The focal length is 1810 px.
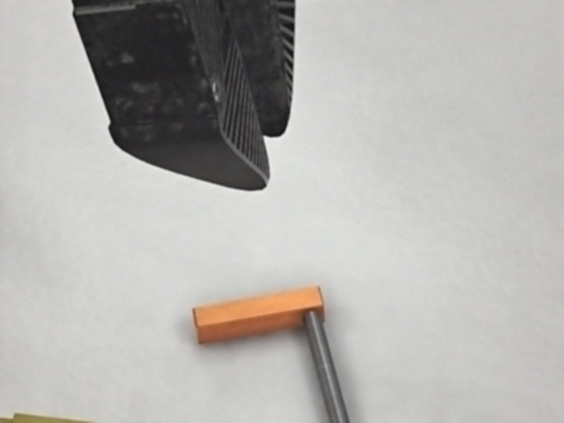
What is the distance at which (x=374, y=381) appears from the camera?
0.55 metres

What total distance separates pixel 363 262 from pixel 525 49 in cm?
11.8

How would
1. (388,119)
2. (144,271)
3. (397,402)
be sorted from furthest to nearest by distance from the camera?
(388,119) → (144,271) → (397,402)

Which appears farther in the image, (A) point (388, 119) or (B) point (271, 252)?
(A) point (388, 119)

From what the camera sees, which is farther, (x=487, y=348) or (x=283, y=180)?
(x=283, y=180)

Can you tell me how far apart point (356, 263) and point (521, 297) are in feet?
0.18

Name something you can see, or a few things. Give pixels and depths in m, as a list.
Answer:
- orange block [226, 326]: 0.559 m

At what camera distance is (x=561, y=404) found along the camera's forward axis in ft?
1.78

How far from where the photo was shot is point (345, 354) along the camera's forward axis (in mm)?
559

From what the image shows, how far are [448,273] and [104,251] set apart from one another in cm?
11.2

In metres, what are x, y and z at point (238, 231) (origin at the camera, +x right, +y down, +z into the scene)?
(-0.014, 0.007, 0.598)

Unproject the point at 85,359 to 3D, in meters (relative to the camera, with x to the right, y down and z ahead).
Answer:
(-0.061, 0.046, 0.563)

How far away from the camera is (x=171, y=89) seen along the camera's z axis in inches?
16.45

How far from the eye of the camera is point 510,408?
1.778 feet

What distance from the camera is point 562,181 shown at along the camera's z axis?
607mm

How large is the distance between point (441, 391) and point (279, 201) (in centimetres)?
9.6

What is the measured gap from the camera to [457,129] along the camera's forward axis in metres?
0.63

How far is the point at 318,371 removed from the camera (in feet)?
1.80
